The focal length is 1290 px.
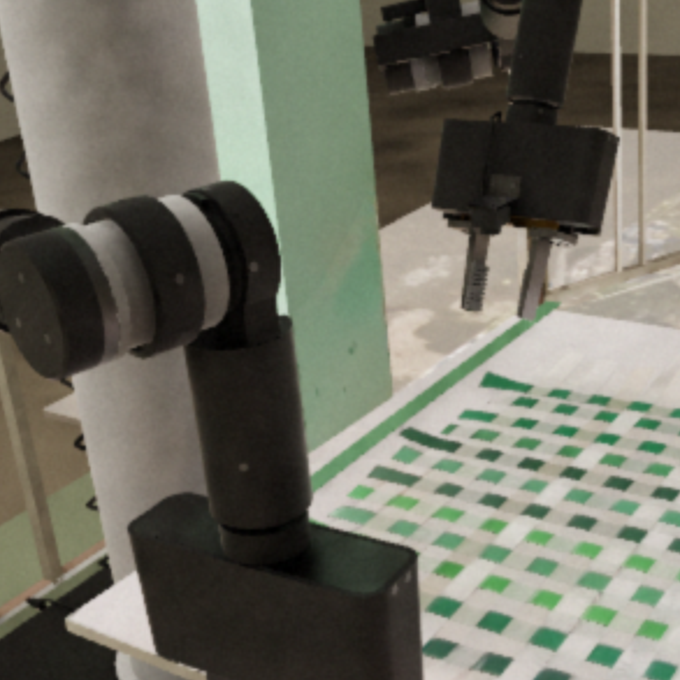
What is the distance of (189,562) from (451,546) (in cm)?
28.2

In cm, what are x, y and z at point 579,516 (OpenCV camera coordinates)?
(16.2, 12.0, 86.3)

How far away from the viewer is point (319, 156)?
70.08 inches

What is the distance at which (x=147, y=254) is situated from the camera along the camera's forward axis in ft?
1.62

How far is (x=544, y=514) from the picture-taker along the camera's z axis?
0.87 m

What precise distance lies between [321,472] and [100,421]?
0.40m

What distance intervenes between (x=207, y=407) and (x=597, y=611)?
32.1 centimetres

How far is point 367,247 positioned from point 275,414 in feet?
4.49

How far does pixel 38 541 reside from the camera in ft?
5.65

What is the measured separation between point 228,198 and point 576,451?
0.50 meters

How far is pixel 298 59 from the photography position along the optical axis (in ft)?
5.62

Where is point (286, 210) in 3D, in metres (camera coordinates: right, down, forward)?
(-0.071, -0.172, 1.737)

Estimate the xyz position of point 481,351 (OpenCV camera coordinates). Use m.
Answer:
(0.126, 0.011, 1.147)

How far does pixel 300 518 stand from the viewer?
0.59 meters

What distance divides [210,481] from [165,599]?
85mm

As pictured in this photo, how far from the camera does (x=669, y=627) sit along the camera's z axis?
0.73 m

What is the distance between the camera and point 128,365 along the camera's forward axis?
1245mm

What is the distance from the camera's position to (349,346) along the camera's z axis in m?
1.91
